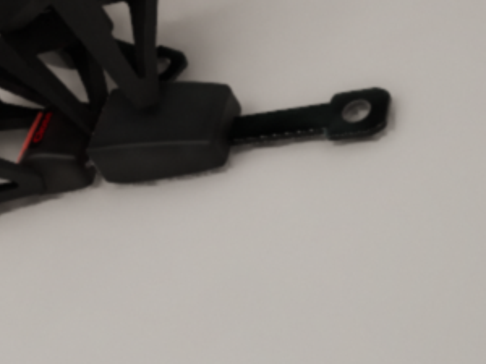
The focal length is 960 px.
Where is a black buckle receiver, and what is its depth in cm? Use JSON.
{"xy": [201, 130], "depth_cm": 48.7}
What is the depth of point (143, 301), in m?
0.465
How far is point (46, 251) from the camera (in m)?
0.526
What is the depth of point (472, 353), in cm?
36.2
